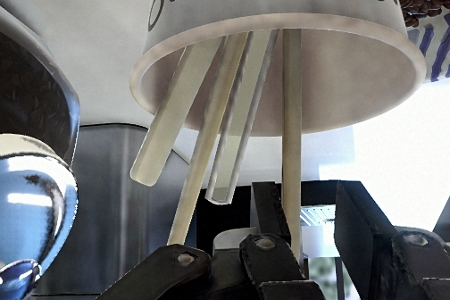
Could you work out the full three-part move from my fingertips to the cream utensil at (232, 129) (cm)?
Left: 1.9 centimeters / up: 1.4 centimeters / forward: 4.2 centimeters

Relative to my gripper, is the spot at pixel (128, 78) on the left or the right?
Left

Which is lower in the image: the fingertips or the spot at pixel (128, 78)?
The fingertips

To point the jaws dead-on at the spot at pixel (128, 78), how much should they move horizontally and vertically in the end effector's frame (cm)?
Left: 8.9 centimeters / down: 1.6 centimeters

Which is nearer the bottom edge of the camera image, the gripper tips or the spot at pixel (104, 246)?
The spot at pixel (104, 246)

